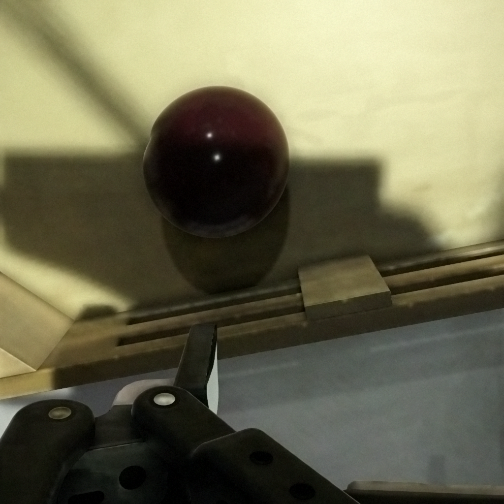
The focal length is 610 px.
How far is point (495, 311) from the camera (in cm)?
26.6
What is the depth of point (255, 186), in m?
0.20
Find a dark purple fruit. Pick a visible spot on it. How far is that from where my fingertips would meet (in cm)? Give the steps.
Where the fingertips would meet: pixel (363, 343), depth ≈ 17.1 cm
Dark purple fruit: pixel (220, 138), depth ≈ 19.5 cm
Forward = object depth - fingertip depth = 19.5 - 17.1 = 2.4 cm
Right of the fingertips ≈ -4.2 cm
Down from the fingertips ≈ -6.3 cm
Distance = √(forward² + right² + down²) = √(2.4² + (-4.2)² + (-6.3)²) = 7.9 cm
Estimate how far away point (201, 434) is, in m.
0.10
